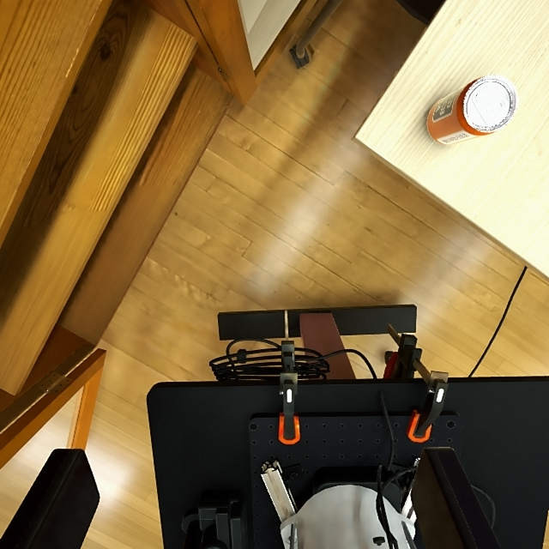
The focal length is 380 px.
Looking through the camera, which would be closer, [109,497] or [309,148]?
[309,148]

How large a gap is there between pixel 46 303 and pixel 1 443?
28.5cm

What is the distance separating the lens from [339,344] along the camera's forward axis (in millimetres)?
946

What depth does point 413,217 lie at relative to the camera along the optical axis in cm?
120.5

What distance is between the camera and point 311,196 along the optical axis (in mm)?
1199

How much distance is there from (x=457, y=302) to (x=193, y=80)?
106.1 cm

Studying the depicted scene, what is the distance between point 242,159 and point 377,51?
1.638ft

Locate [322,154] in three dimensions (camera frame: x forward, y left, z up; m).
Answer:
(1.170, -0.147, 0.370)

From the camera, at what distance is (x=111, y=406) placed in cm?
138.9

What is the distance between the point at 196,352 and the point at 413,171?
1.034m

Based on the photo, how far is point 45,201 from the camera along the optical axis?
0.764 m

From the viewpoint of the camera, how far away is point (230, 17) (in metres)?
0.554

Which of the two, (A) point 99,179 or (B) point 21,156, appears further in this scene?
(A) point 99,179

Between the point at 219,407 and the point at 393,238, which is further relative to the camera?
the point at 393,238

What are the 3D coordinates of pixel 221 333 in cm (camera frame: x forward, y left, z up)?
(120.8, 16.8, -18.8)

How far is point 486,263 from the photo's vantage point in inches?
48.51

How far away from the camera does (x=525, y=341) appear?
50.75 inches
